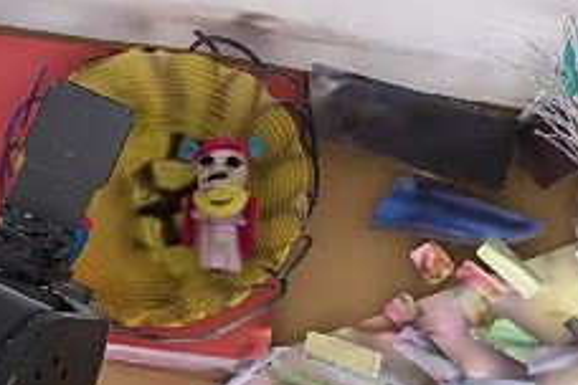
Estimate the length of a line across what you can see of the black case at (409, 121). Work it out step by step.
Actual span ≈ 5.8 cm
Edges: (396, 169), (418, 91)
Apparent span = √((418 − 396)² + (169 − 91)²) = 81 px
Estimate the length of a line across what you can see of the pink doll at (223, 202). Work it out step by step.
Actual span ≈ 9.4 cm
Edges: (223, 136), (223, 272)
Apparent span = 272 − 136 = 136 px
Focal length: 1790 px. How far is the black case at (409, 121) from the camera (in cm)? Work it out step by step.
Depth = focal length × actual span ÷ apparent span = 1790 × 5.8 ÷ 81 = 128.2 cm
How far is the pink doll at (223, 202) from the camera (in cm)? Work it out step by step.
Depth = focal length × actual span ÷ apparent span = 1790 × 9.4 ÷ 136 = 123.7 cm
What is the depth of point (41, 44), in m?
1.27
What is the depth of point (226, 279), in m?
1.22
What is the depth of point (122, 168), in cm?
124.6
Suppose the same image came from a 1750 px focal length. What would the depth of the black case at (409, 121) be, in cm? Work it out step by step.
Depth = focal length × actual span ÷ apparent span = 1750 × 5.8 ÷ 81 = 125.3 cm
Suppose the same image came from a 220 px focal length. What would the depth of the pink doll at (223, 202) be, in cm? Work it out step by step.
Depth = focal length × actual span ÷ apparent span = 220 × 9.4 ÷ 136 = 15.2 cm
